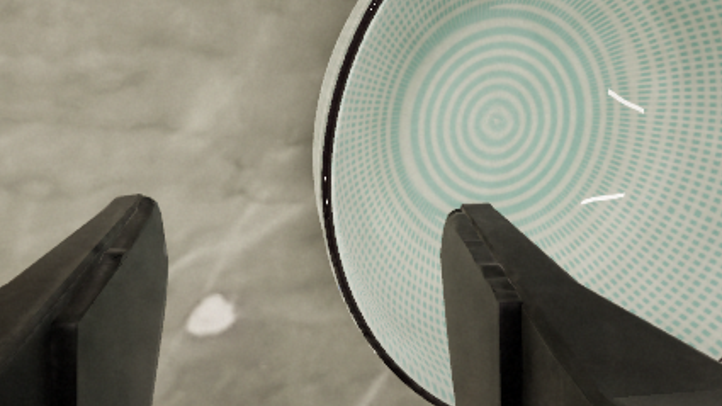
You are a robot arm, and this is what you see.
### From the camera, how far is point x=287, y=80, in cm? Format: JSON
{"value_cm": 24.5}

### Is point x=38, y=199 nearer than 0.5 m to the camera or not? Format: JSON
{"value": true}

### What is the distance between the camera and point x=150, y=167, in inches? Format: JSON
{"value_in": 9.4}

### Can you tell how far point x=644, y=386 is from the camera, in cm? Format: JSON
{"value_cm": 8.1}

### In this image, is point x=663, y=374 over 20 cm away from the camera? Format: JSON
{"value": false}

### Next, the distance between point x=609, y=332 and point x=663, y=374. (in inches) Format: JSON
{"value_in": 0.4}

